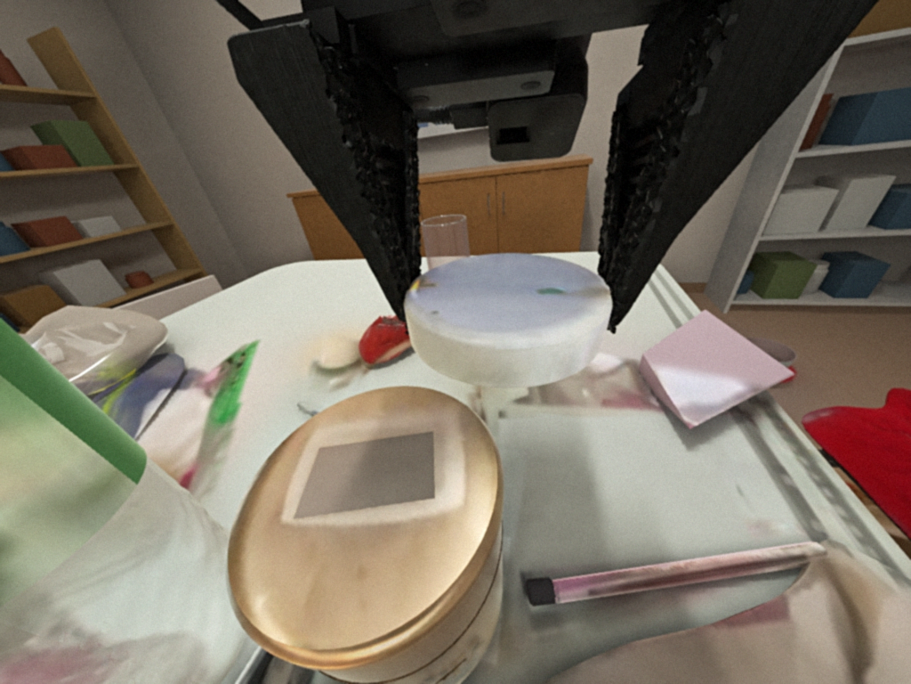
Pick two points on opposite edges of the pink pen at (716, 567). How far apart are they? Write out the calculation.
Actual span: about 12.6 cm
Edges: (555, 591), (827, 551)
Span in pixels = sqrt((827 - 555)^2 + (591 - 551)^2) = 275 px
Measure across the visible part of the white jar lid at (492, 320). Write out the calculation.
Actual span: about 5.7 cm
Edges: (406, 320), (608, 320)
Span in pixels = 608 - 406 = 202 px
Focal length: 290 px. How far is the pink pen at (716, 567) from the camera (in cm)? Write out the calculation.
Depth = focal length * actual span / span in pixels = 290 * 12.6 / 275 = 13.3 cm
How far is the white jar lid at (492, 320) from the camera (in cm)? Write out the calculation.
Depth = focal length * actual span / span in pixels = 290 * 5.7 / 202 = 8.2 cm
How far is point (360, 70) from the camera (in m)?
0.075
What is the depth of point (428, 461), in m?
0.101
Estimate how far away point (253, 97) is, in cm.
6.4
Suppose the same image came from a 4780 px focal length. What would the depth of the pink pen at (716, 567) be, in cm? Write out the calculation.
Depth = focal length * actual span / span in pixels = 4780 * 12.6 / 275 = 219.0 cm
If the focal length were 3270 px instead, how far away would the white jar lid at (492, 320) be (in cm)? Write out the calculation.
Depth = focal length * actual span / span in pixels = 3270 * 5.7 / 202 = 92.3 cm
